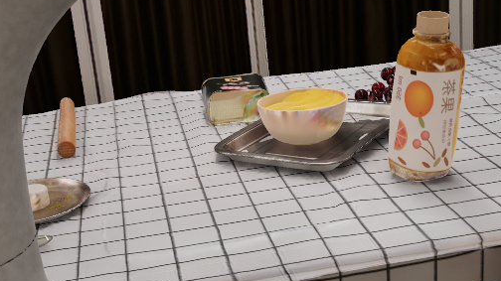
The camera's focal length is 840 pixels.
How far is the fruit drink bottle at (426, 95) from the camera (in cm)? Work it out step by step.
True size ≈ 18.5 cm
Endpoints: (417, 181), (436, 11)
Size in pixels = √((436 − 417)² + (181 − 11)²) = 171 px
Distance from the camera = focal length × true size ÷ size in pixels = 840 × 18.5 ÷ 171 = 90.9 cm
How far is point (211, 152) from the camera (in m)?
1.093
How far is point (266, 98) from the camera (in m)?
1.120
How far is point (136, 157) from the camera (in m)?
1.115
